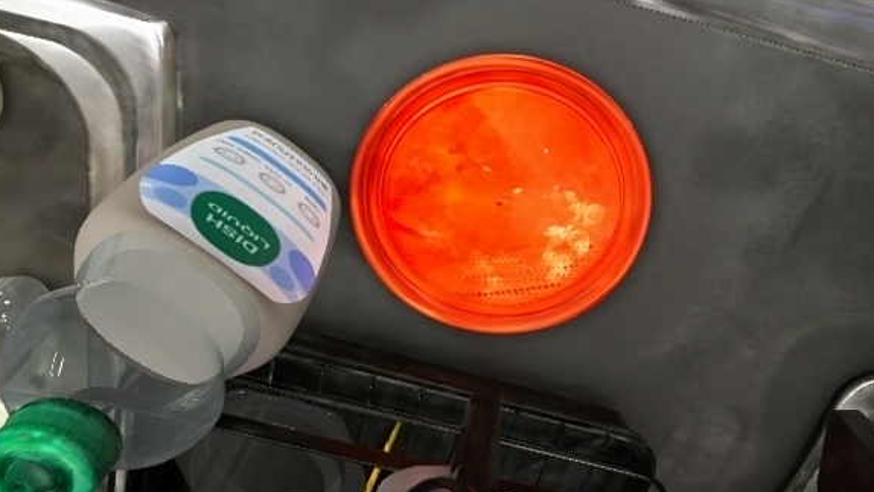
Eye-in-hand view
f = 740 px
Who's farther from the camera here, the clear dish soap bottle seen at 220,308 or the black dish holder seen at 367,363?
When the clear dish soap bottle seen at 220,308 and the black dish holder seen at 367,363 are compared by camera distance, the farther is the black dish holder.
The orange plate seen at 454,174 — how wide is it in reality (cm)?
To fit around the orange plate seen at 454,174, the fingers should spread 16.0 cm.
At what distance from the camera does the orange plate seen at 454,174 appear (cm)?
Looking through the camera, the orange plate seen at 454,174 is about 39.1 cm away.
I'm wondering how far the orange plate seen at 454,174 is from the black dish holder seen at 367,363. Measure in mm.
As the crow flies, the black dish holder seen at 367,363 to the orange plate seen at 454,174 is 110 mm.
